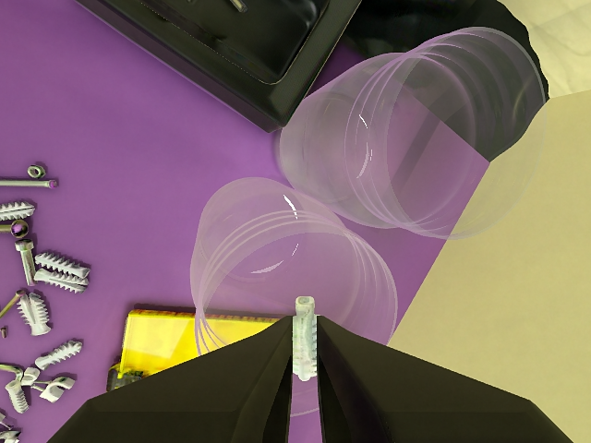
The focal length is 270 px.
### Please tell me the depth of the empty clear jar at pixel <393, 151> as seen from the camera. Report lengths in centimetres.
21.9

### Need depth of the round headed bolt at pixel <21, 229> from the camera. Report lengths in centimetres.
18.6

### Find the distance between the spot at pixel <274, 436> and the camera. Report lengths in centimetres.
7.1

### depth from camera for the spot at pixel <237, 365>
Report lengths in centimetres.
4.4

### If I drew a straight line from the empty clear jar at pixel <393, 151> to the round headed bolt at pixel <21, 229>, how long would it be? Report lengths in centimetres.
27.3

